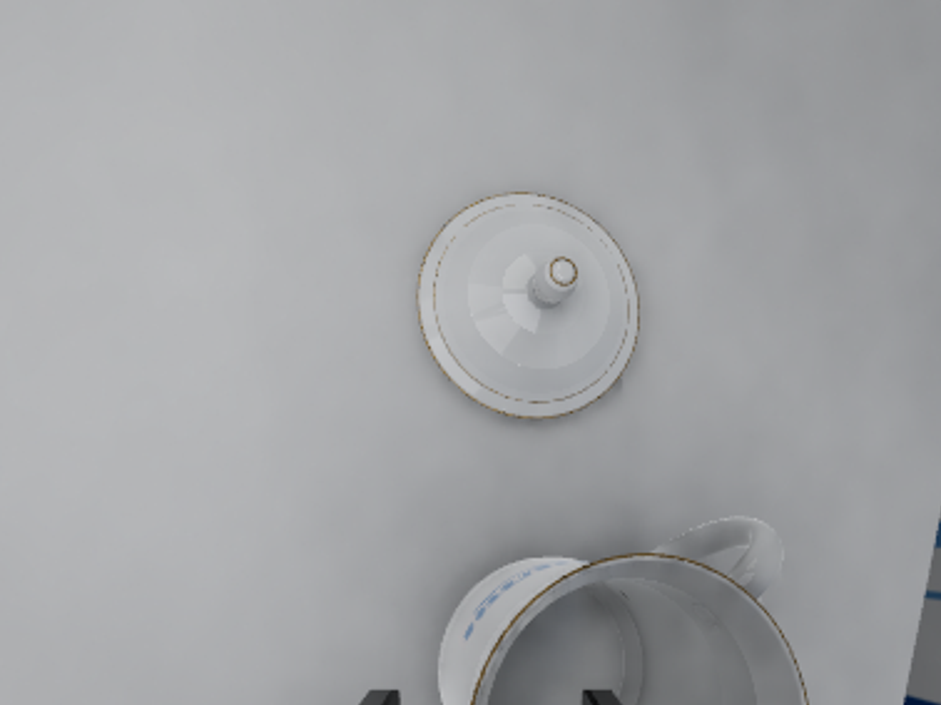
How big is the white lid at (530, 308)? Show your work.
Physical span ~ 9.1 cm
Edges: (445, 223), (610, 388)
Span in pixels = sqrt((610 - 445)**2 + (388 - 223)**2) = 233 px
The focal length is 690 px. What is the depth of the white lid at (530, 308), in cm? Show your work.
Distance = focal length * physical span / span in pixels = 690 * 9.1 / 233 = 26.9 cm
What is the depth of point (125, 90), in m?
0.250
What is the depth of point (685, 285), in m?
0.293
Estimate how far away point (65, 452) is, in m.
0.234
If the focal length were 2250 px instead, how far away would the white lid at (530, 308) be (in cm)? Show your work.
Distance = focal length * physical span / span in pixels = 2250 * 9.1 / 233 = 87.9 cm
